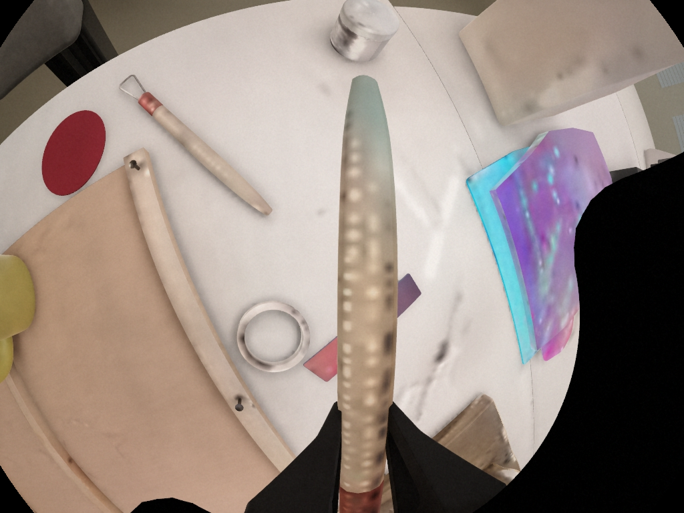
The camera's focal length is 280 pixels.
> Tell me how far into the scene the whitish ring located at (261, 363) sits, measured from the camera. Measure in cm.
21.8 cm
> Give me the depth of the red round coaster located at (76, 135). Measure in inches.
6.4 in
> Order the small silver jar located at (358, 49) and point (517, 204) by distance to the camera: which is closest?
the small silver jar located at (358, 49)
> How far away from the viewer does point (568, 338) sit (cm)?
38.3 cm
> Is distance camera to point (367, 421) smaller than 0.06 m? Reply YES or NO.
NO
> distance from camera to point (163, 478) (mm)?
186 mm
